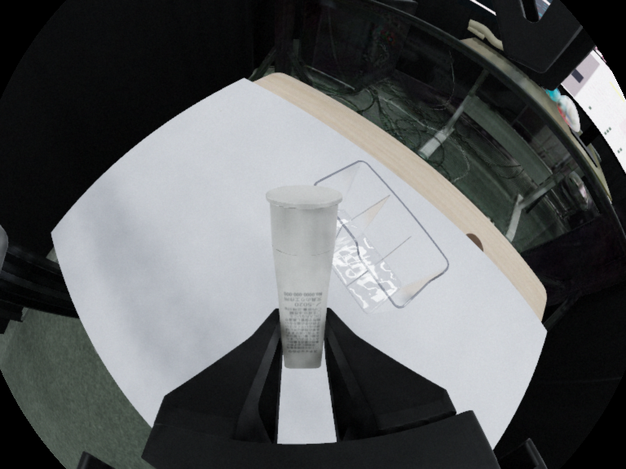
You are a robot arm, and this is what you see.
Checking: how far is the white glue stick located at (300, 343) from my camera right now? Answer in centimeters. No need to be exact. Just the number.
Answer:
10
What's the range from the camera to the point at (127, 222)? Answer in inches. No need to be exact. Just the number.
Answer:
10
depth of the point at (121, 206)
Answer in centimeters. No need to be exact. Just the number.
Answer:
27
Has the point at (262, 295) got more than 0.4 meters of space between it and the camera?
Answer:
Nope.
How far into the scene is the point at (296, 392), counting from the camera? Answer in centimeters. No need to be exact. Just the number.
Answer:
21
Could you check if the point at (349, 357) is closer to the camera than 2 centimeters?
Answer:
Nope.
